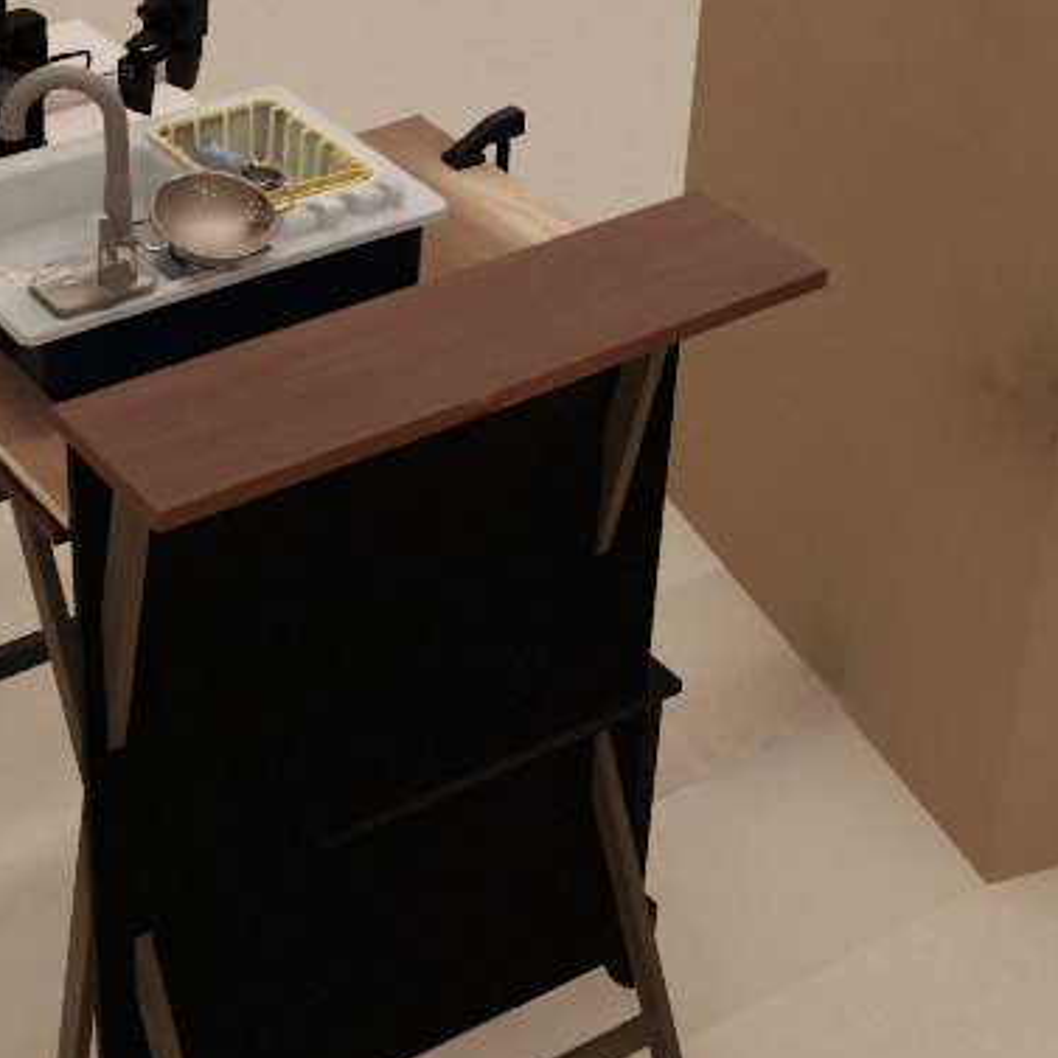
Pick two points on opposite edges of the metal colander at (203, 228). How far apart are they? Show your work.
Real size ≈ 8.7 cm
Edges: (180, 266), (237, 176)
Size in pixels = √((237 − 180)² + (266 − 176)²) = 107 px
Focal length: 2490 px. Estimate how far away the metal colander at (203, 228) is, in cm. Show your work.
Distance = focal length × real size / size in pixels = 2490 × 8.7 / 107 = 202.5 cm
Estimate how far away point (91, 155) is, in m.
2.104
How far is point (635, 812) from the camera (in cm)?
229.4
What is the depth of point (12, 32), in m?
2.209
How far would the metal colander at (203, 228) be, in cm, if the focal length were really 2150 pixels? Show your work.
Distance = focal length × real size / size in pixels = 2150 × 8.7 / 107 = 174.8 cm
